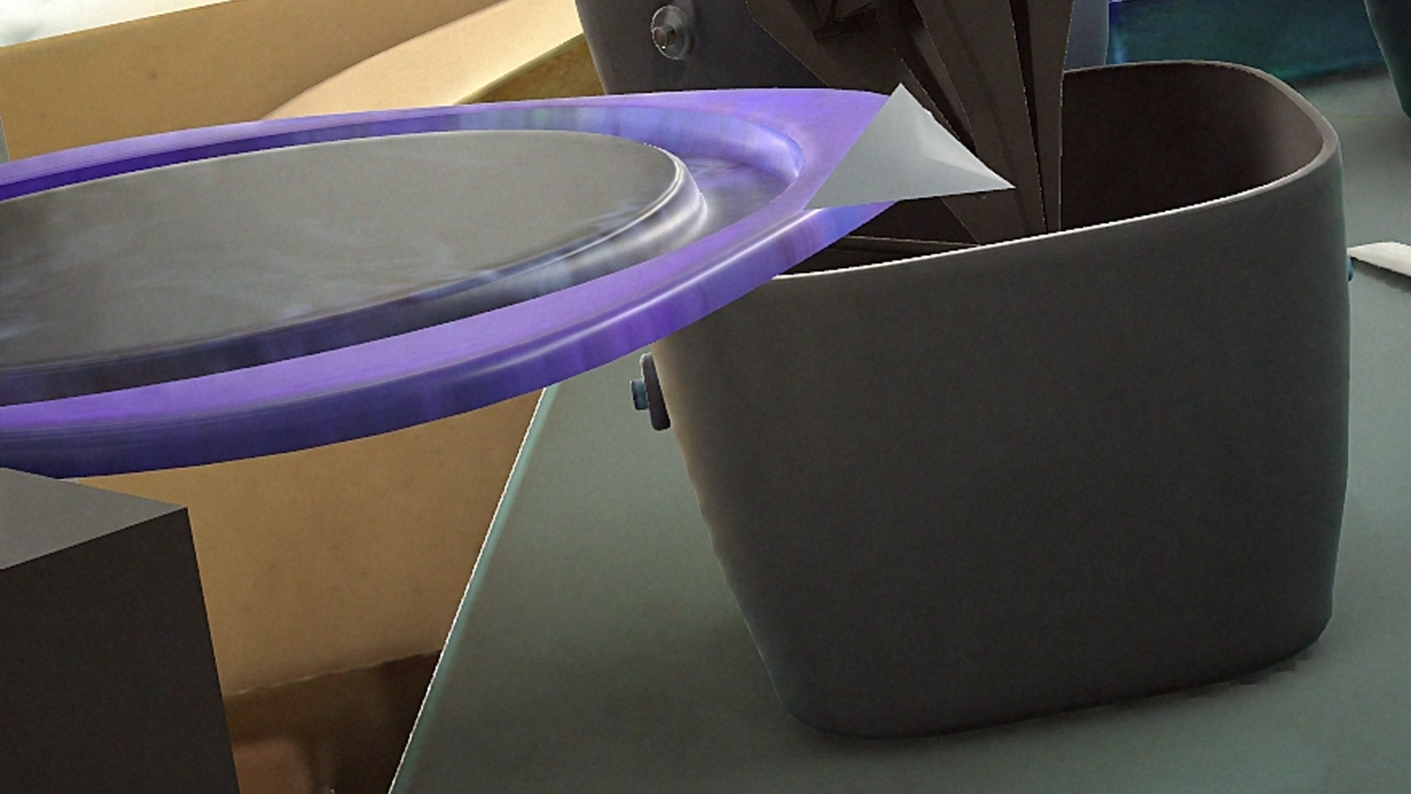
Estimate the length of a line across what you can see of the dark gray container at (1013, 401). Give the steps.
True size: about 13.2 cm
Opposite edges: (684, 464), (1349, 338)
Size in pixels = sqrt((1349 - 684)^2 + (464 - 338)^2) = 677 px
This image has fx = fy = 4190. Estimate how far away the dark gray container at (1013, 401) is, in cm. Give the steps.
Distance from the camera = focal length * true size / size in pixels = 4190 * 13.2 / 677 = 81.7 cm
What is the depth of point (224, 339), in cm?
38.7
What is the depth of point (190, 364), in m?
0.39
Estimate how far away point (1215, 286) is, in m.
0.80
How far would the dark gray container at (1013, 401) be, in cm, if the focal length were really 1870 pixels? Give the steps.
Distance from the camera = focal length * true size / size in pixels = 1870 * 13.2 / 677 = 36.5 cm
